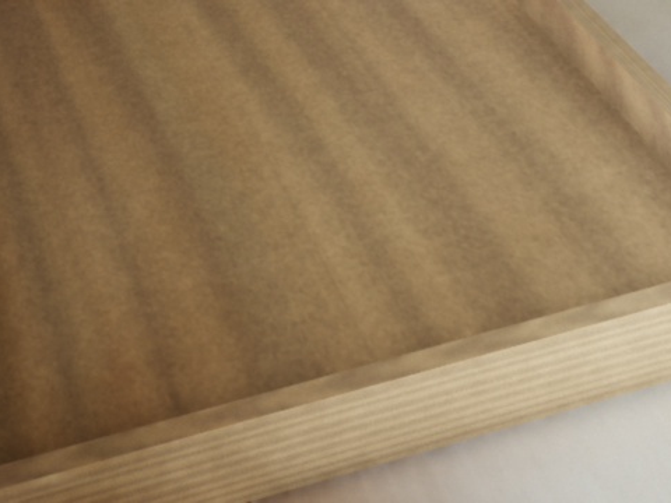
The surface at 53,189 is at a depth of 20 inches.
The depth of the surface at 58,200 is 20 inches.
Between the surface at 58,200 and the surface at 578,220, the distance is 6 inches.
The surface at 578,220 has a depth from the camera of 18 inches.
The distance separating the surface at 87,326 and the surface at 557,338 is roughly 5 inches.
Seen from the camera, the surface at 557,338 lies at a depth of 15 inches.
